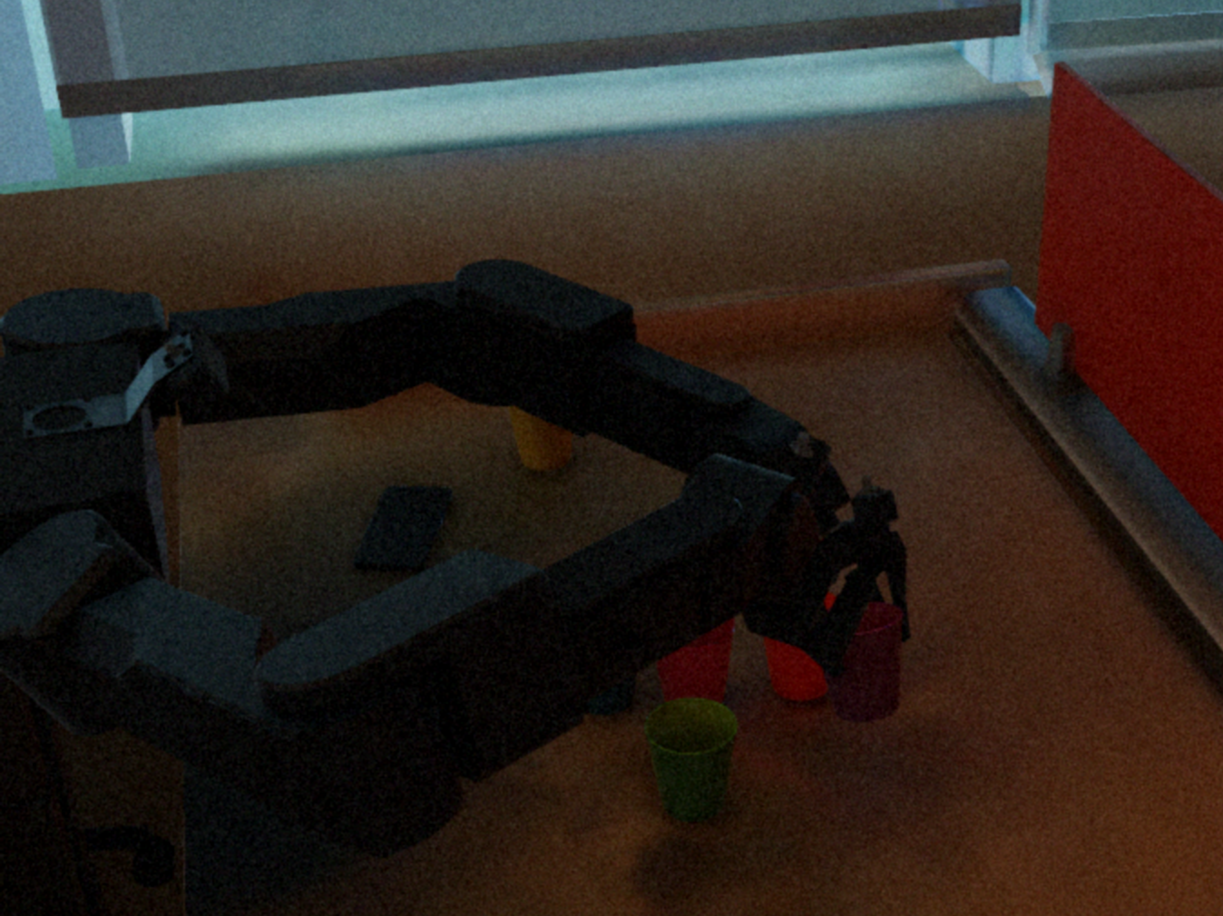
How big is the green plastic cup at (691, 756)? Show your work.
Actual span ≈ 10.2 cm
Endpoints: (691, 698), (691, 821)
Span in pixels = 821 − 698 = 123 px
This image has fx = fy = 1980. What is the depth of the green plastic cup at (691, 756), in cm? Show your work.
Depth = focal length × actual span / span in pixels = 1980 × 10.2 / 123 = 164.2 cm
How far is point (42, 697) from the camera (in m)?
1.342
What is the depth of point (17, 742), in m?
1.561
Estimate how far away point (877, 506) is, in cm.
153.1
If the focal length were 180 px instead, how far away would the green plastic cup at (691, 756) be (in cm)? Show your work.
Depth = focal length × actual span / span in pixels = 180 × 10.2 / 123 = 14.9 cm
